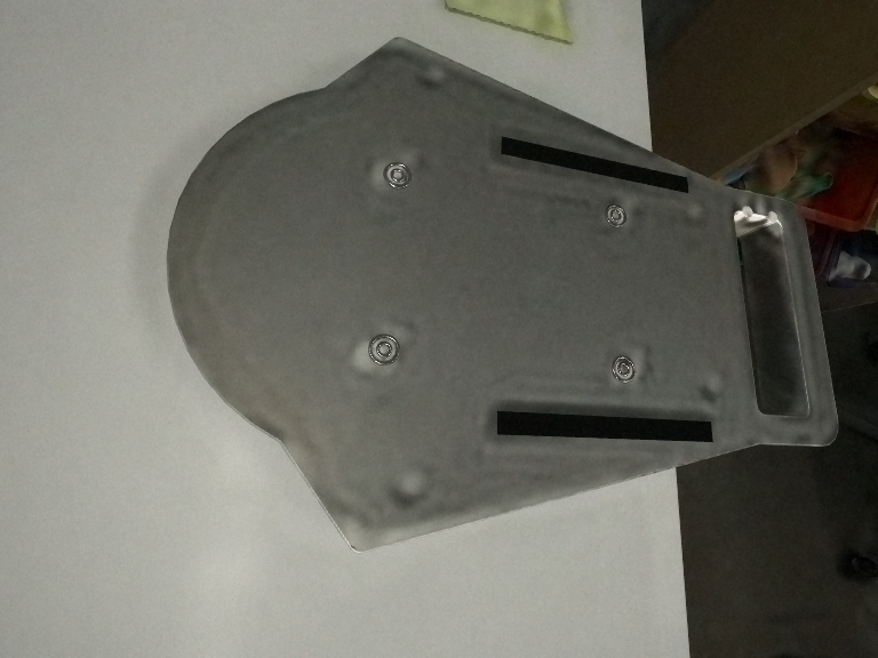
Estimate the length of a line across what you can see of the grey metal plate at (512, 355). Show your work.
Actual size ≈ 18.1 cm
Opposite edges: (439, 53), (543, 503)
Apparent size = sqrt((543 - 439)^2 + (503 - 53)^2) = 462 px
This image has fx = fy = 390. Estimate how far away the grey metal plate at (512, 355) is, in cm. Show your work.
Depth = focal length * actual size / apparent size = 390 * 18.1 / 462 = 15.3 cm
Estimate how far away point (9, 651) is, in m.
0.111
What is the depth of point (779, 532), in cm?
106.1
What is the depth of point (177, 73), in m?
0.155
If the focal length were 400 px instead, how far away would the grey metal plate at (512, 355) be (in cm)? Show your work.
Depth = focal length * actual size / apparent size = 400 * 18.1 / 462 = 15.7 cm
